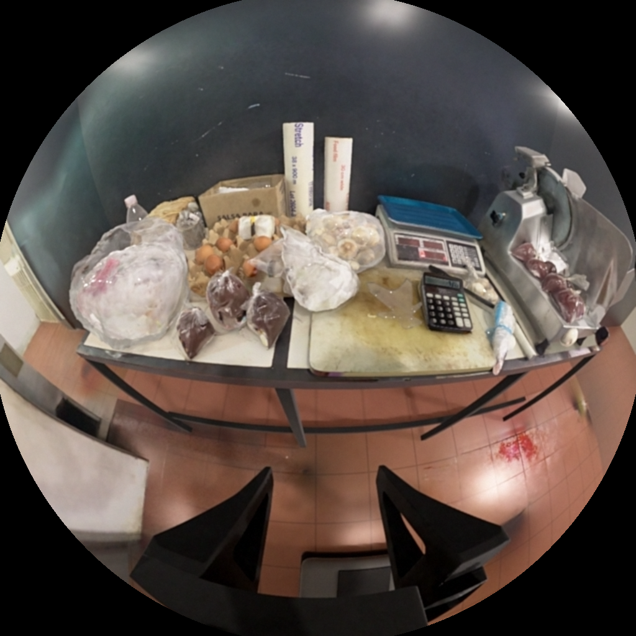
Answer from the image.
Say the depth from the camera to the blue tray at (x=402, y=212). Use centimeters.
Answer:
Its depth is about 63.5 centimeters.
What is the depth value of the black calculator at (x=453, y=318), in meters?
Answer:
Its depth is about 0.415 meters.
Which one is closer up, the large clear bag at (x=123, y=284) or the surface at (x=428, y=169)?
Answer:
The large clear bag at (x=123, y=284) sits closer.
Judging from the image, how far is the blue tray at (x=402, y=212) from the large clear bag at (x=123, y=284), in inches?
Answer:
29.8 inches or so.
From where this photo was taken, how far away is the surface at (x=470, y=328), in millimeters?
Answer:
400 millimeters or so.
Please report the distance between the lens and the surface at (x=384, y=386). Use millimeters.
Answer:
It's roughly 386 millimeters from the lens.
